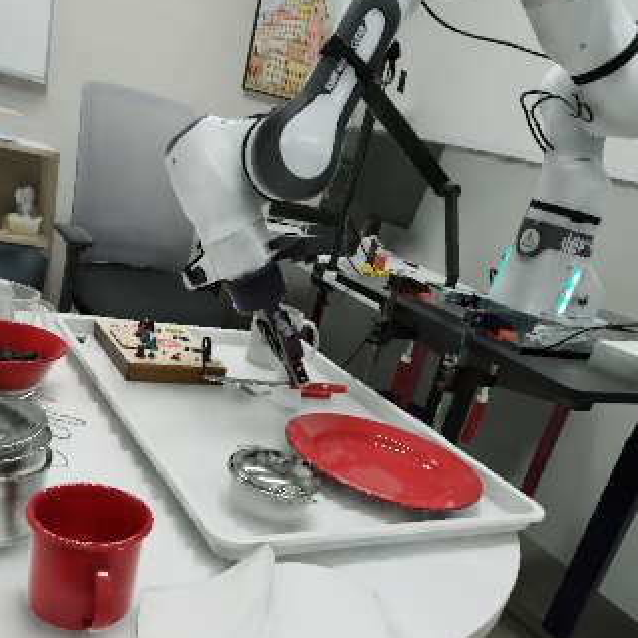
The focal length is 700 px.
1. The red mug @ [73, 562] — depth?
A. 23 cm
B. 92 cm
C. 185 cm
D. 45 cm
D. 45 cm
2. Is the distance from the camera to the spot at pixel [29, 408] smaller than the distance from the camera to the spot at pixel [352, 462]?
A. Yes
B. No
A. Yes
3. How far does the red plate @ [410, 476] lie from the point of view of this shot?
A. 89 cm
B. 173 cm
A. 89 cm
